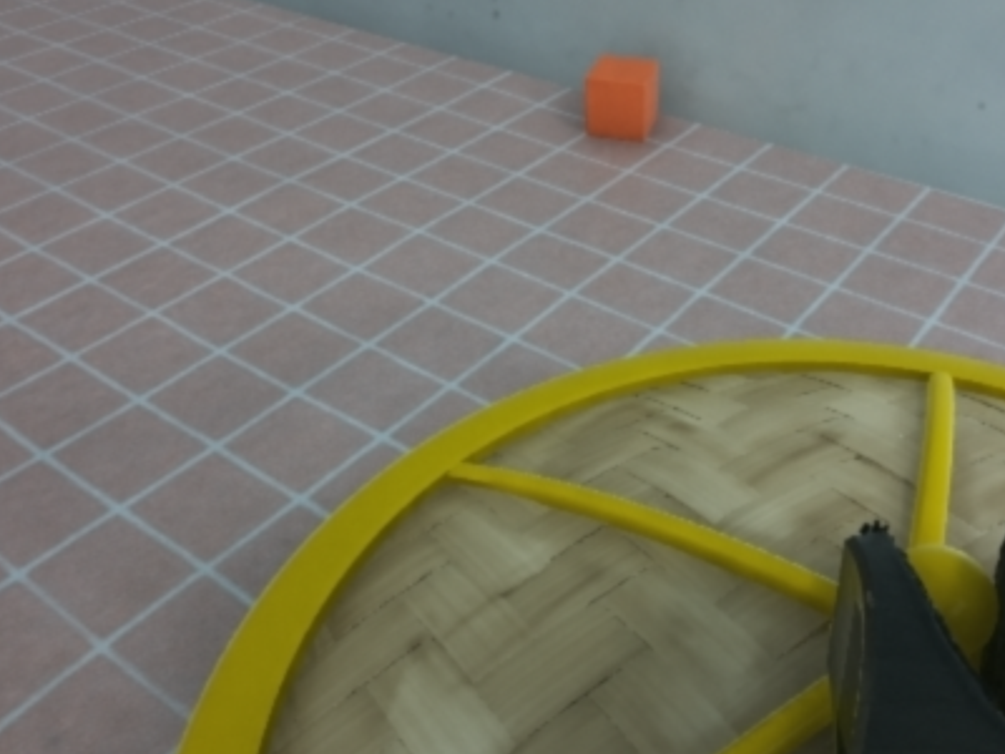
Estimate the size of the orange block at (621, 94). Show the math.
Actual size ≈ 4.4 cm
Edge pixels: (617, 137), (625, 58)
Size in the image = √((625 - 617)² + (137 - 58)²) = 79 px
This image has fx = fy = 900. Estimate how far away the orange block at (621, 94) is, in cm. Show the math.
Distance from the camera = focal length · actual size / size in the image = 900 · 4.4 / 79 = 50.1 cm
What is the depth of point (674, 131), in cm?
52.7
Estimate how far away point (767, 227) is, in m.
0.450
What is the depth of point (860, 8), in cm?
46.4
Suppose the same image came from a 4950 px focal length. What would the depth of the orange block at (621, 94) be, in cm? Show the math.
Distance from the camera = focal length · actual size / size in the image = 4950 · 4.4 / 79 = 275.7 cm
